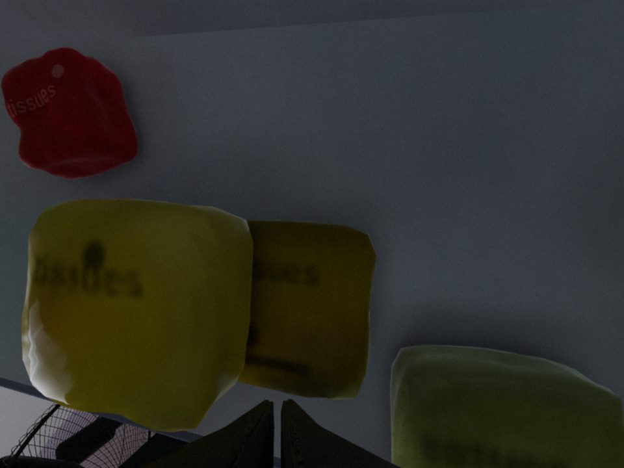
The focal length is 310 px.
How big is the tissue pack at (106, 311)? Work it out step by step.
Actual size ≈ 10.8 cm
Edge pixels: (24, 304), (249, 323)
Size in the image = √((249 − 24)² + (323 − 304)²) = 226 px
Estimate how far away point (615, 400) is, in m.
0.146
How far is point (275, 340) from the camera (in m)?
0.181
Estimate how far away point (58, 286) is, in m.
0.144
